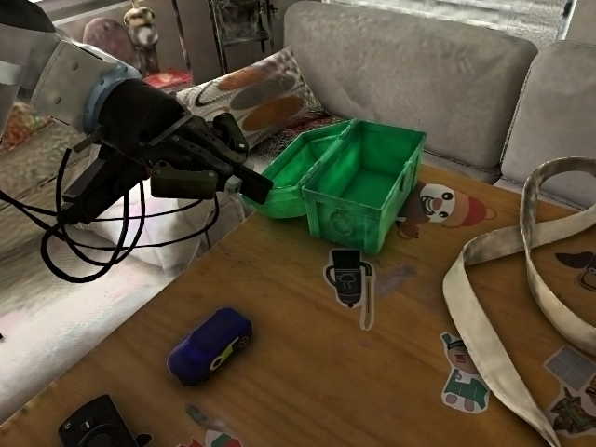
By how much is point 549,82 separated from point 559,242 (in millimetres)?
910

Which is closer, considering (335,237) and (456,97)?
(335,237)

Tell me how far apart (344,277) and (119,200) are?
1064mm

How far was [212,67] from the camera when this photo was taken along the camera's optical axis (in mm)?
2156

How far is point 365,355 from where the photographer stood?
34.3 cm

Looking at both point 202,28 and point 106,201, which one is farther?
point 202,28

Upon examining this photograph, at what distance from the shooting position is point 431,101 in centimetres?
139.1

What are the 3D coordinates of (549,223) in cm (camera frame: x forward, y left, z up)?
(43.4, -24.2, 0.0)

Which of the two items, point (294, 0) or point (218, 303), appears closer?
point (218, 303)

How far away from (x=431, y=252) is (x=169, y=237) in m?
0.938

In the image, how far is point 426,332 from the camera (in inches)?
13.99

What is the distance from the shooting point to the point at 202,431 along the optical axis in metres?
0.306

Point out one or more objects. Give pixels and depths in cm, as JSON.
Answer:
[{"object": "bag", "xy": [502, 371], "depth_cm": 31.9}, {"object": "green box", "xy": [360, 193], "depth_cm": 49.0}, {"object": "round ornament", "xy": [142, 24], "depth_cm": 171.9}, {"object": "toy car", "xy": [223, 331], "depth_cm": 33.9}]

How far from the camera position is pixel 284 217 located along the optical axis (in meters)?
0.461

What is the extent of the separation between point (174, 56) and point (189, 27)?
14.1 centimetres

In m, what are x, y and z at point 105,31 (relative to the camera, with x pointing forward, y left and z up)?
(1.663, 0.709, 0.709)

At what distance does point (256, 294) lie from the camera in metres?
0.395

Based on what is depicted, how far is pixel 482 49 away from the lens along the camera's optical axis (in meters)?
1.256
